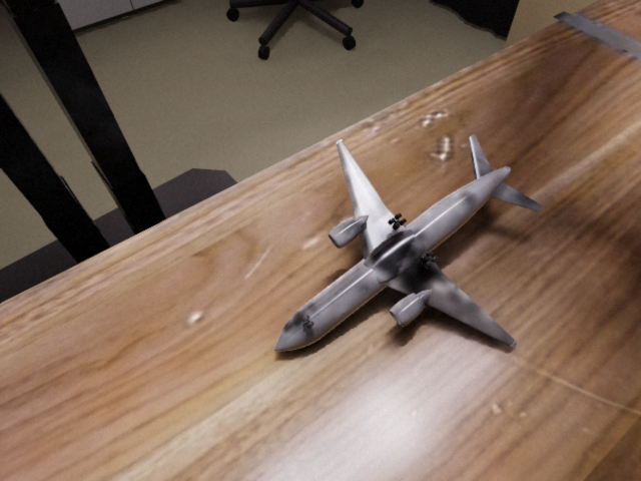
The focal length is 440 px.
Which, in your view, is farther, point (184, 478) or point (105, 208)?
point (105, 208)

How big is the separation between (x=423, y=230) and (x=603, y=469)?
11.3 centimetres

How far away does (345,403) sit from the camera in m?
0.183

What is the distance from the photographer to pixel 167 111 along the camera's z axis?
1686mm

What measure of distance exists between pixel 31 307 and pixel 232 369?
106mm

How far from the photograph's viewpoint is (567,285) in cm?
21.4

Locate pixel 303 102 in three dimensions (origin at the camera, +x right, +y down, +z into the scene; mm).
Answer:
(-63, -529, 1700)

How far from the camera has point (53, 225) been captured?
1.961 feet

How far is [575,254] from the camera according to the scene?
22.4cm

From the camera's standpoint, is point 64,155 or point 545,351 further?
point 64,155

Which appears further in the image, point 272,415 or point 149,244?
point 149,244

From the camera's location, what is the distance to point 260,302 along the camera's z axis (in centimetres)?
21.2

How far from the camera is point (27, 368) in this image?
0.195 meters

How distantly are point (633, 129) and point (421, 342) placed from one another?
0.677 feet

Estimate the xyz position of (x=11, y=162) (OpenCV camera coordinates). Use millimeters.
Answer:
(-358, -90, 513)

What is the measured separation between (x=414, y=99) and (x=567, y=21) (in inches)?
6.53

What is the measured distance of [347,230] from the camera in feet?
0.629
